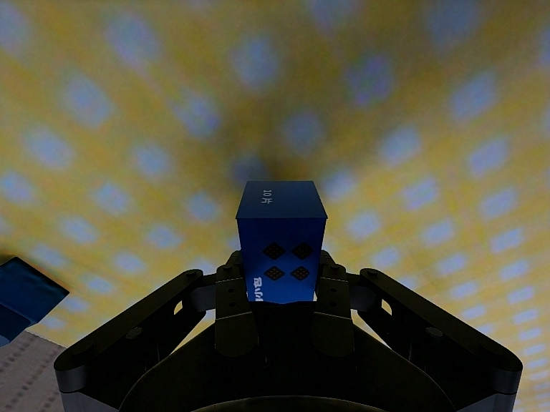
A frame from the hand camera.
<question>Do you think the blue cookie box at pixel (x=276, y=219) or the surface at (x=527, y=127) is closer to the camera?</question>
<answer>The blue cookie box at pixel (x=276, y=219) is closest.</answer>
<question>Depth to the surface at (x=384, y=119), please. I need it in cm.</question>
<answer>It's 15.1 centimetres away.</answer>
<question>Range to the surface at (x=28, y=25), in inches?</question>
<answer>Maybe 4.8 inches.</answer>
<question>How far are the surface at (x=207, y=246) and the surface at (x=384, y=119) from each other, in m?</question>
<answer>It's about 0.198 metres.</answer>
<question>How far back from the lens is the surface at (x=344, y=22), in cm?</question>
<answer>That's 12.4 centimetres.</answer>
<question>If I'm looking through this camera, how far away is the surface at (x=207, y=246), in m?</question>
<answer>Close to 0.206 metres.</answer>
